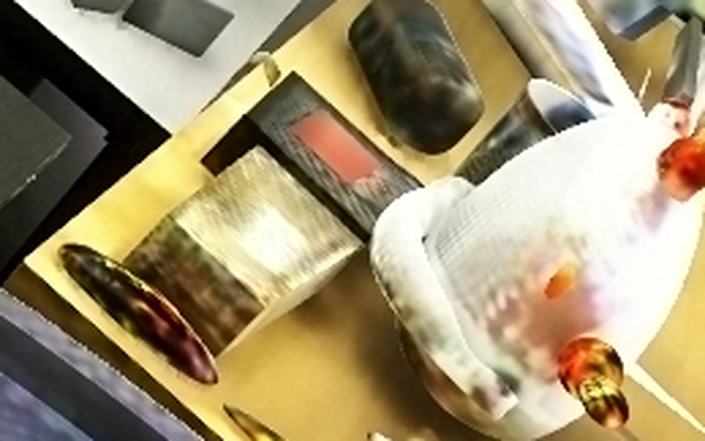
From the camera, how far is pixel (681, 77)? Round it.
roughly 2.0 m
How much distance lies between the small box at (246, 224) and the white dome at (551, 300), point to point? Round it.
roughly 0.2 m
Depth to pixel (50, 428), please. Round it.
roughly 1.0 m
distance from camera to the small box at (246, 224)? Round it.
roughly 1.4 m
is the white dome at (551, 300) nearer to camera compared to pixel (42, 200)
yes
Taking pixel (303, 428) as the reference, how far behind it is pixel (676, 401) in depth? Round it.
roughly 0.4 m
How distant is pixel (42, 200) from pixel (681, 77)? Round it.
roughly 1.3 m
How far back from the lens is pixel (308, 317)? Round it.
roughly 1.5 m
